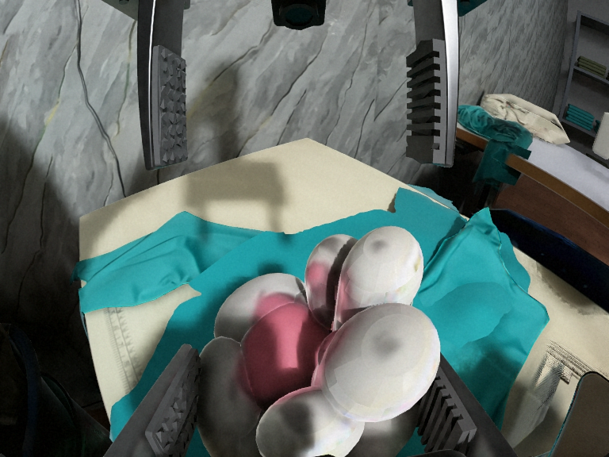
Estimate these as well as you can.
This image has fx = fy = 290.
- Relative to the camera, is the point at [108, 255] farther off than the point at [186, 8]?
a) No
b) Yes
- b
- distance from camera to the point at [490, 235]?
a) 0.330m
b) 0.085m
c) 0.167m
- a
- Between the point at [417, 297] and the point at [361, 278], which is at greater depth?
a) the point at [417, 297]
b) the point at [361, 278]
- a
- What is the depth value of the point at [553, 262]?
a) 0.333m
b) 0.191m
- a
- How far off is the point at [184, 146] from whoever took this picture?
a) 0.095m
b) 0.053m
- a
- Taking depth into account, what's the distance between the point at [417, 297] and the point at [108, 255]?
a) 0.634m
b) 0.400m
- b
